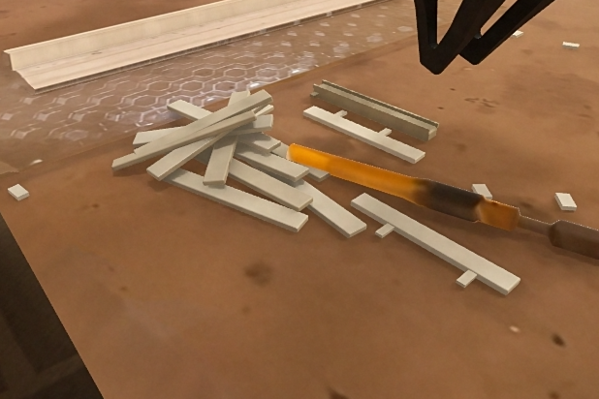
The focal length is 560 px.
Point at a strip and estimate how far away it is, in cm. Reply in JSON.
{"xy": [181, 145], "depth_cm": 32.1}
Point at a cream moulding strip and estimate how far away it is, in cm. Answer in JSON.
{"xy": [150, 45], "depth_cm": 46.5}
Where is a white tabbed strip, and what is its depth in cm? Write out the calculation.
Position in the image: (436, 243)
Endpoints: (350, 205), (509, 292)
Apparent size = √((509 − 350)² + (292 − 205)²) = 181 px
Real size ≈ 8.5 cm
Depth = focal length × real size / apparent size = 560 × 8.5 / 181 = 26.3 cm
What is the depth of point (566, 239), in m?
0.257
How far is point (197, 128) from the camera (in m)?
0.330
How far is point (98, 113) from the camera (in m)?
0.379
